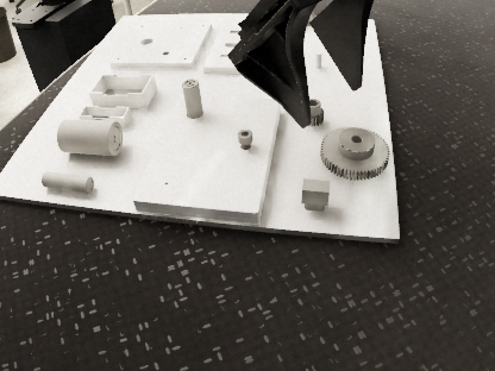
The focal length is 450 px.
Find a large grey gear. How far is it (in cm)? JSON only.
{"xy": [343, 153], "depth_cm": 37.8}
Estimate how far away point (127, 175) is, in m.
0.40
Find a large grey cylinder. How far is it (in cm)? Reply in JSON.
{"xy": [94, 142], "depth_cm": 40.4}
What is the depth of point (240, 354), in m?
0.28
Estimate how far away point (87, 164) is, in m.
0.42
